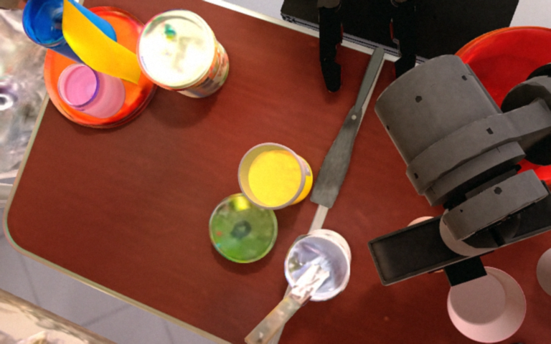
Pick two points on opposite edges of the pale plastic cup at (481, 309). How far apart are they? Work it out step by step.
Physical span ≈ 11.8 cm
Opposite edges: (455, 326), (520, 287)
Span in pixels = sqrt((520 - 455)^2 + (326 - 287)^2) = 76 px
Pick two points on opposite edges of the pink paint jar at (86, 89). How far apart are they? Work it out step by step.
Physical span ≈ 12.3 cm
Opposite edges: (58, 77), (123, 104)
Span in pixels = sqrt((123 - 58)^2 + (104 - 77)^2) = 70 px
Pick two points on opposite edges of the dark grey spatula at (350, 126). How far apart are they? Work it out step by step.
Physical span ≈ 30.0 cm
Opposite edges: (319, 204), (382, 48)
Span in pixels = sqrt((382 - 319)^2 + (204 - 48)^2) = 168 px
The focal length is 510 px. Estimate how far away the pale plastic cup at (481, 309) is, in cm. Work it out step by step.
Distance = focal length * physical span / span in pixels = 510 * 11.8 / 76 = 79.2 cm
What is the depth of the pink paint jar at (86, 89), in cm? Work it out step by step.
Distance = focal length * physical span / span in pixels = 510 * 12.3 / 70 = 89.6 cm
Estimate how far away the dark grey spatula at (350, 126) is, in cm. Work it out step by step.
Distance = focal length * physical span / span in pixels = 510 * 30.0 / 168 = 91.1 cm
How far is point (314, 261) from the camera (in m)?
0.826
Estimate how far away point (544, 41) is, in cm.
74.0
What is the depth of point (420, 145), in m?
0.318
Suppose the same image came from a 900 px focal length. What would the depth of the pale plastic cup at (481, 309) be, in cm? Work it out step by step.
Distance = focal length * physical span / span in pixels = 900 * 11.8 / 76 = 139.7 cm
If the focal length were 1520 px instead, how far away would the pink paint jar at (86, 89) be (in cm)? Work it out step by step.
Distance = focal length * physical span / span in pixels = 1520 * 12.3 / 70 = 267.1 cm
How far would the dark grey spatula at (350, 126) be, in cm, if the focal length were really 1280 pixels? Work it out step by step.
Distance = focal length * physical span / span in pixels = 1280 * 30.0 / 168 = 228.6 cm
